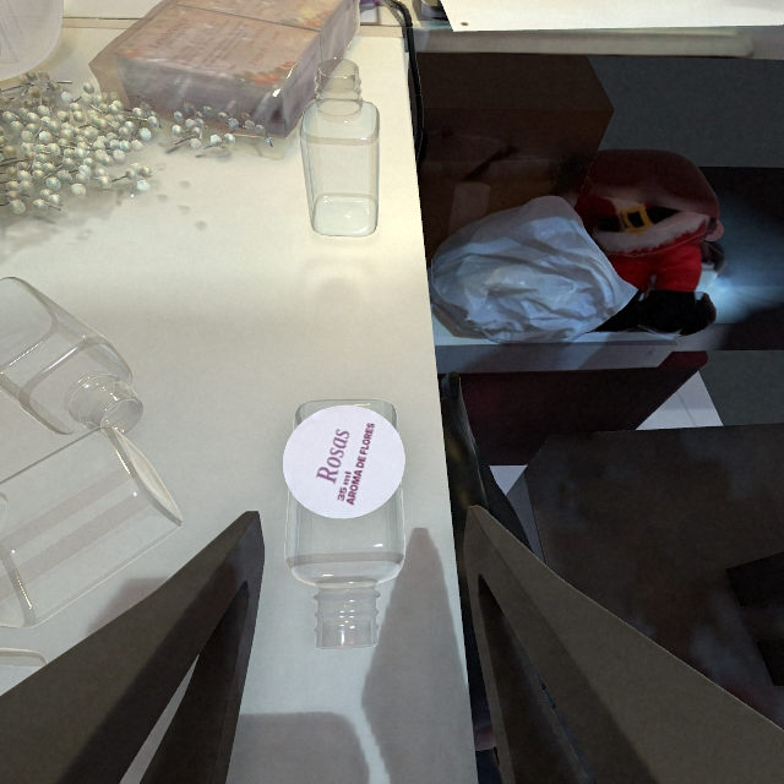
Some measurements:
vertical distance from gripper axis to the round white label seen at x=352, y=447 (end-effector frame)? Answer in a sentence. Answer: To line the gripper up with the round white label seen at x=352, y=447 in its own frame, it must move 0.5in up.
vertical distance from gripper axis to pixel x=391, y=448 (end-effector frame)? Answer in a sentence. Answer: To line the gripper up with pixel x=391, y=448 in its own frame, it must move 0.5in up.
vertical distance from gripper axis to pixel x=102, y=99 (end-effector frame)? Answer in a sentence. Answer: To line the gripper up with pixel x=102, y=99 in its own frame, it must move 3.8in up.
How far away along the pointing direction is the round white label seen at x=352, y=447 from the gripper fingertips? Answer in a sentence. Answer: The forward distance from the fingertips along the gripper's axis to the round white label seen at x=352, y=447 is 0.6in.
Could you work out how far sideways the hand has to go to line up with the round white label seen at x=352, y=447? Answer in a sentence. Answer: Laterally, the round white label seen at x=352, y=447 lies away from the gripper tips by 0.1in to the left.
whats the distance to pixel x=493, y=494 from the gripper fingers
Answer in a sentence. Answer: Distance from the claw tips to pixel x=493, y=494 is estimated at 11.4in.
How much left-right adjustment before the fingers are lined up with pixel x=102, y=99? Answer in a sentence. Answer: Compared with the fingertips, pixel x=102, y=99 sits off to the side by 5.1in to the left.
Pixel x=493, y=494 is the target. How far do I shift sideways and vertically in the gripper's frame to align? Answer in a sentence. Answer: To center pixel x=493, y=494 on the tool axis, the gripper moves 3.8in to the right and 6.8in down.
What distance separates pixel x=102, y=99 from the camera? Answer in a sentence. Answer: Along the camera's viewing axis, pixel x=102, y=99 is 9.2in out.
